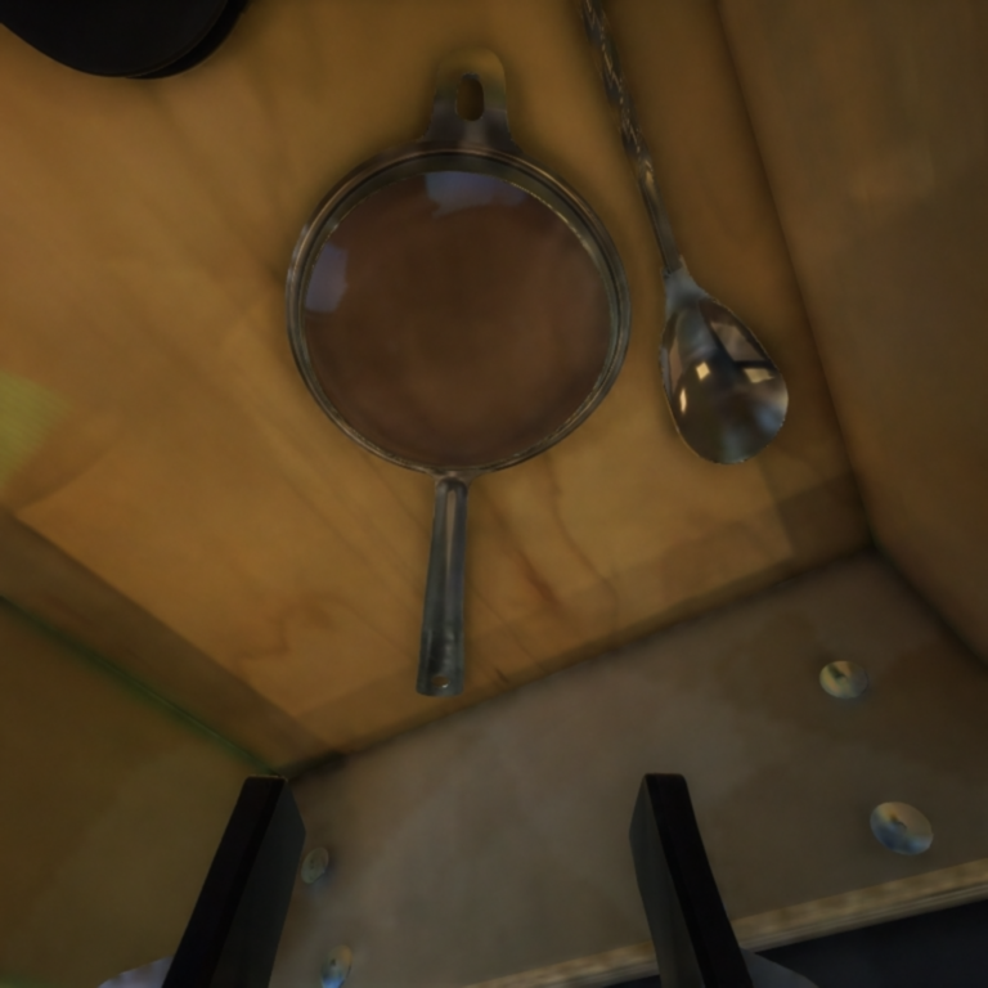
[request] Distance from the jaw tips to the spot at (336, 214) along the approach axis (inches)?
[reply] 2.4 inches
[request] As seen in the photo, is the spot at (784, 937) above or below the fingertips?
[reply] Below
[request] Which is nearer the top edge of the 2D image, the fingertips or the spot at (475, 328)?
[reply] The spot at (475, 328)
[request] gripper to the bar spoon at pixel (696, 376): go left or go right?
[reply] Right
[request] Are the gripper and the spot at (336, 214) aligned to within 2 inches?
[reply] No
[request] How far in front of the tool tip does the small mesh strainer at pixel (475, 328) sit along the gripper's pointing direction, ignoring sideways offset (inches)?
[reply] 2.0 inches
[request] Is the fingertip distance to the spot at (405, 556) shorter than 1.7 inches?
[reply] No
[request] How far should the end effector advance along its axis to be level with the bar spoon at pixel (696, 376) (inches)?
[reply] 2.8 inches
